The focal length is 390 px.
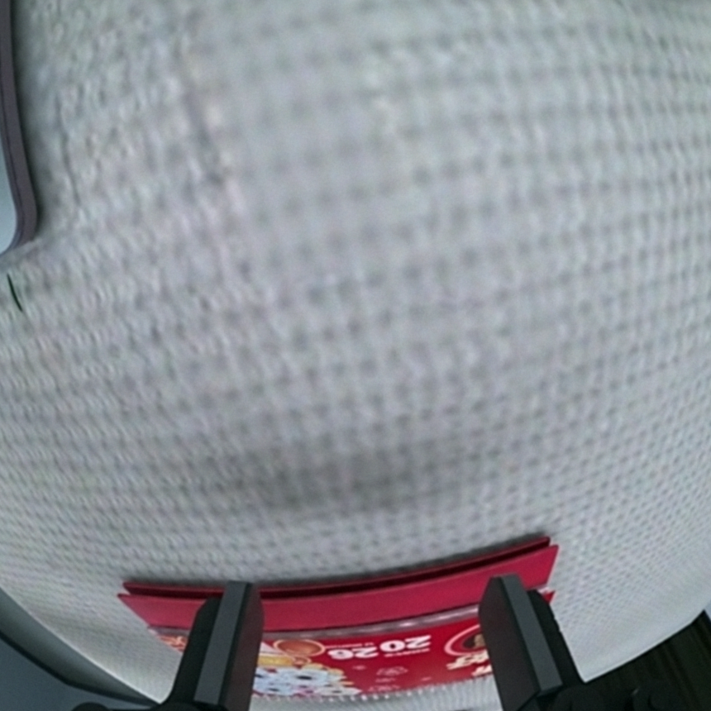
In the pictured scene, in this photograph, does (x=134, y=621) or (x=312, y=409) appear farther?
(x=134, y=621)

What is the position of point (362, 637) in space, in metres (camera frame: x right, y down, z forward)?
(0.004, 0.133, 0.153)

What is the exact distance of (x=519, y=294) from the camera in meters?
0.101

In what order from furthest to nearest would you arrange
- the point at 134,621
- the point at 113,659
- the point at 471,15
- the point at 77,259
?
the point at 113,659 > the point at 134,621 > the point at 77,259 > the point at 471,15

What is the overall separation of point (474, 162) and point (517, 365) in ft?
0.196

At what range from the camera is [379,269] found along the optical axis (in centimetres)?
9.7

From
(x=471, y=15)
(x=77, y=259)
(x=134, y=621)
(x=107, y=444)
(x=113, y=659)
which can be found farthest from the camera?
(x=113, y=659)

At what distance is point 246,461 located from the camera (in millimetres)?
121

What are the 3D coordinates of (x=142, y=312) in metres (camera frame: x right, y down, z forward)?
(-0.059, -0.011, 0.098)

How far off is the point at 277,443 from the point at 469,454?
6.3 cm

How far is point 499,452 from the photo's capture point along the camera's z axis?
12.7 cm

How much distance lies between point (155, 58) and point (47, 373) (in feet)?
0.337

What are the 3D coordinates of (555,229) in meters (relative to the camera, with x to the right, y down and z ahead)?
(0.054, -0.033, 0.094)

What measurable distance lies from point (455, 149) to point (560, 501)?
141 mm

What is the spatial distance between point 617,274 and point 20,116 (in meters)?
0.186

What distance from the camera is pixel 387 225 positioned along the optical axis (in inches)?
3.62

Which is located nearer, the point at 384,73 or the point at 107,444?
the point at 384,73

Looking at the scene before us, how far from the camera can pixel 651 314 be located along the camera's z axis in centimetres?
10.8

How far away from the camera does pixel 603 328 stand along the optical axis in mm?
109

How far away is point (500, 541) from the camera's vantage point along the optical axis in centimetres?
15.2

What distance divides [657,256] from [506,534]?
0.124 m

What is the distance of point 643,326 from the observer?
110 mm

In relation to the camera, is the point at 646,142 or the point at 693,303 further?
the point at 693,303
